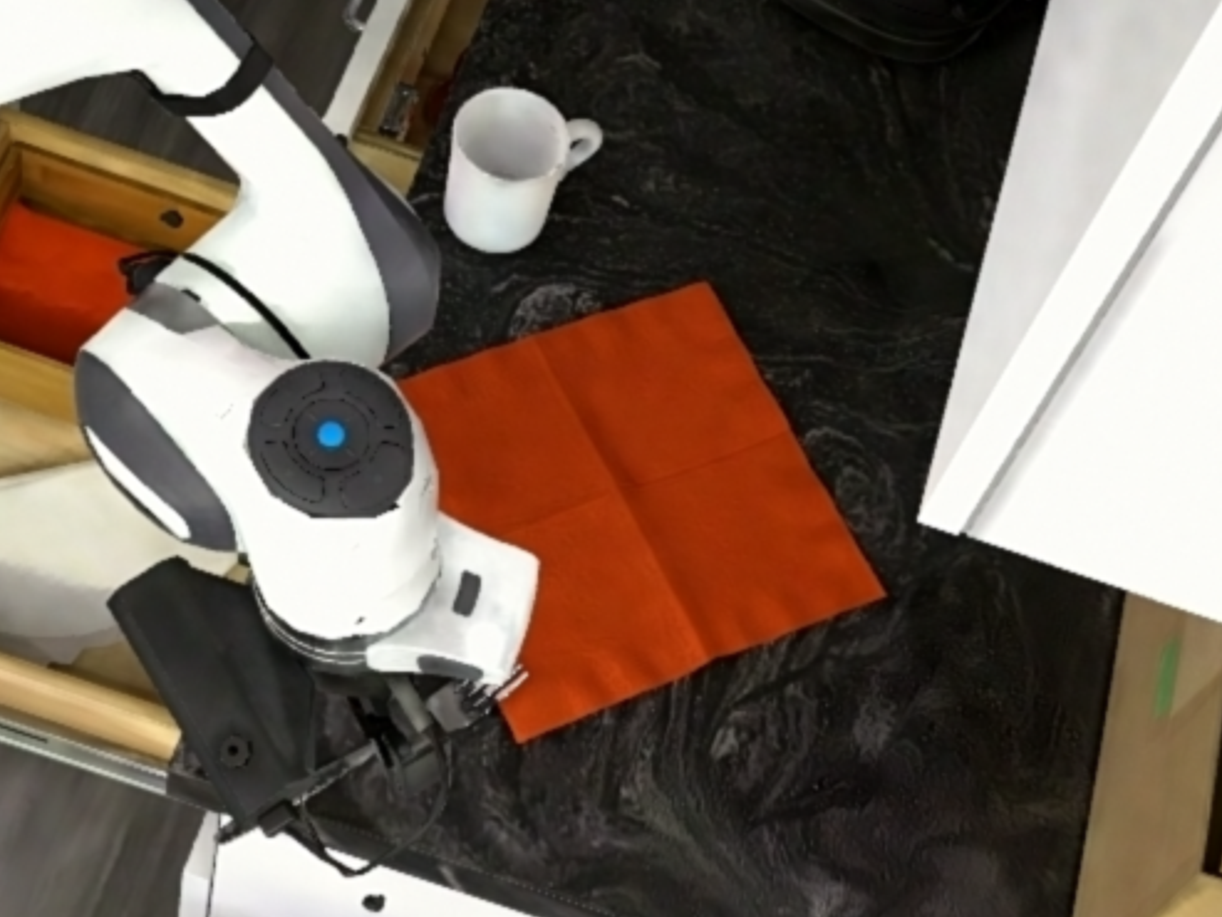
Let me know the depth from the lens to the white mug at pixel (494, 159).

5.4 ft

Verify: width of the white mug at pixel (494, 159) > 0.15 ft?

Yes

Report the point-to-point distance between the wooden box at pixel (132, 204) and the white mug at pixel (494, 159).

0.9 ft

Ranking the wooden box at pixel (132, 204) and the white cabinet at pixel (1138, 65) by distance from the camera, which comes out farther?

The wooden box

